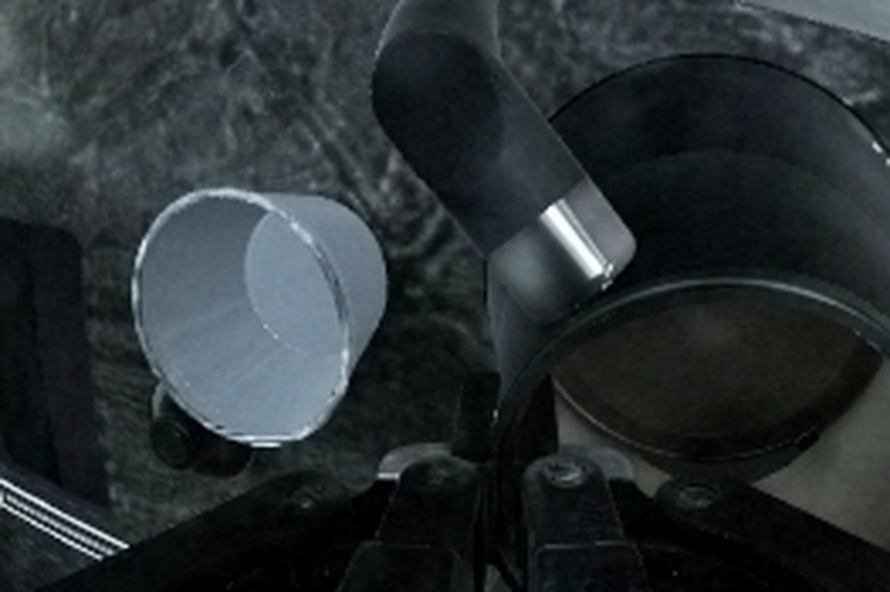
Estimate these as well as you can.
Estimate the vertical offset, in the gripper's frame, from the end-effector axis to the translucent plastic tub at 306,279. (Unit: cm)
down by 3.2 cm
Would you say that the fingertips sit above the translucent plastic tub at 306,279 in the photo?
no
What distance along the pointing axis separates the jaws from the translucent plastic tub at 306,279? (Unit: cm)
21.3 cm
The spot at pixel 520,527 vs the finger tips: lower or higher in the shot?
lower
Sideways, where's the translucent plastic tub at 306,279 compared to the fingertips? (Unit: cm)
left by 11.3 cm
